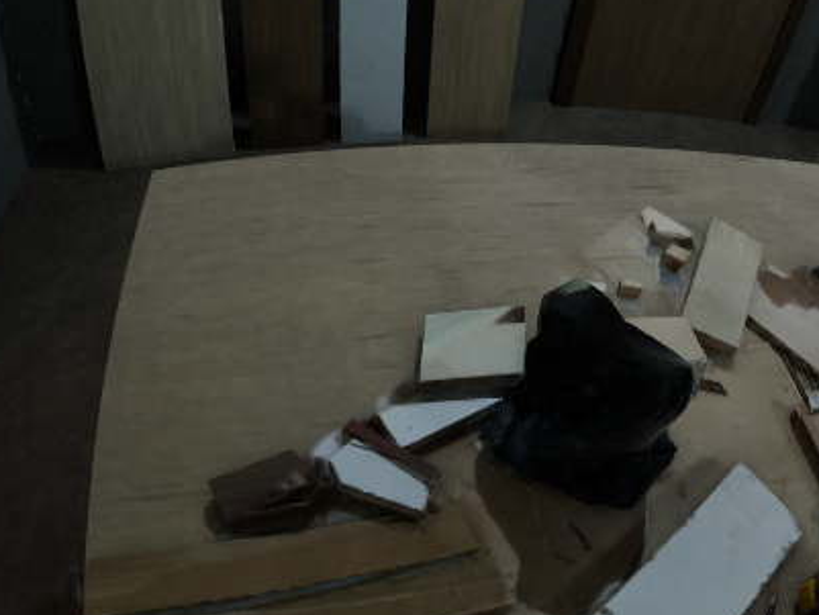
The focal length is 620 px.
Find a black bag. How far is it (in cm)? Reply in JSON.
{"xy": [550, 428], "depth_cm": 54.7}
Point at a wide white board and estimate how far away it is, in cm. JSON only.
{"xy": [683, 587], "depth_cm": 50.4}
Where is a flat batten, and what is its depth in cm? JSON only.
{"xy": [160, 575], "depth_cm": 45.2}
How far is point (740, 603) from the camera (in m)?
0.502
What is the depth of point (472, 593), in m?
0.466
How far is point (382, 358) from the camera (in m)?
0.627
